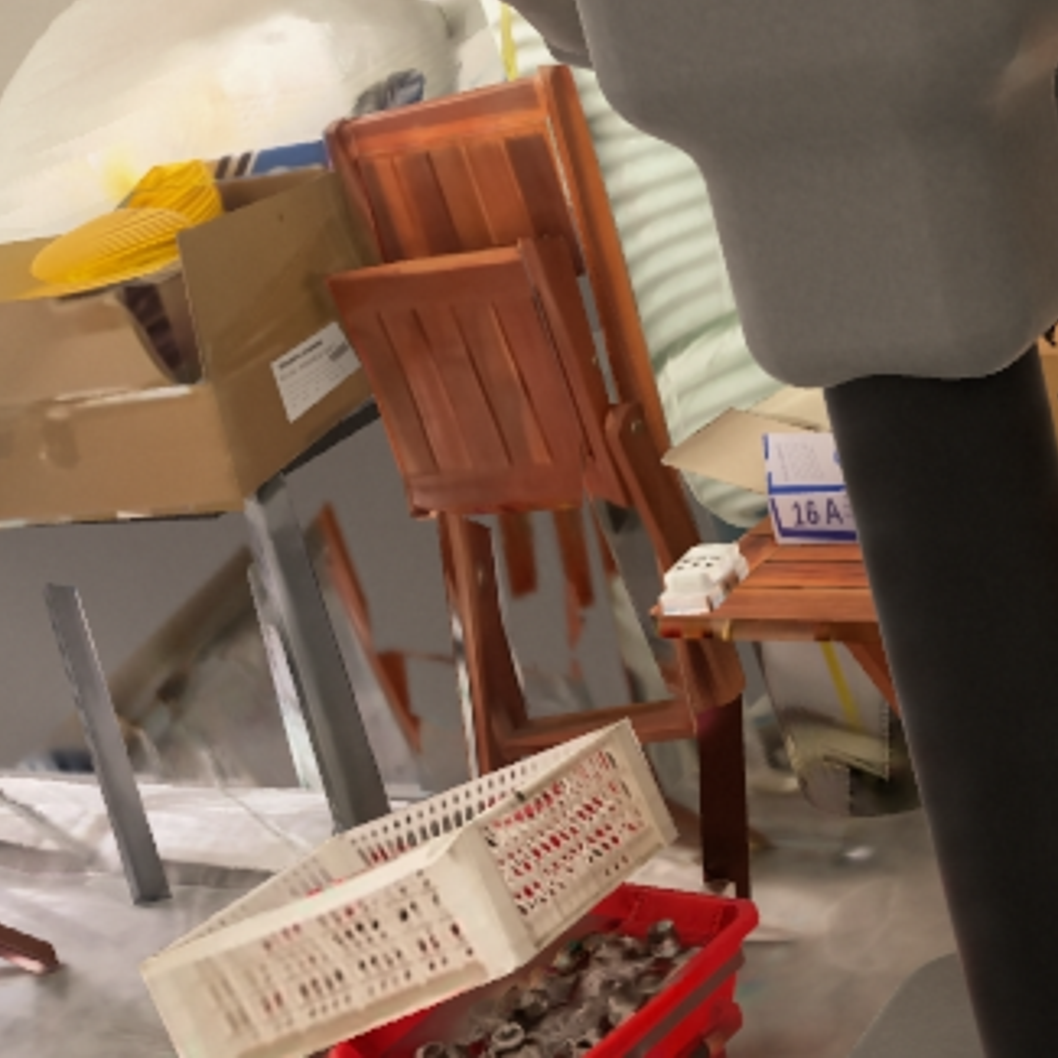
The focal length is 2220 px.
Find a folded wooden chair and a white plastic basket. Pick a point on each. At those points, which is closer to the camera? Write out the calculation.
Folded wooden chair: at (467, 369), depth ≈ 227.2 cm
White plastic basket: at (473, 916), depth ≈ 195.3 cm
Depths: 195.3 < 227.2
Answer: white plastic basket
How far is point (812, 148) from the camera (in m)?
1.197
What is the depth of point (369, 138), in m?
2.352
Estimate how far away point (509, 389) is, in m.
2.249
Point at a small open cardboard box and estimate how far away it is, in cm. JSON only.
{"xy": [808, 502], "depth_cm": 177.3}
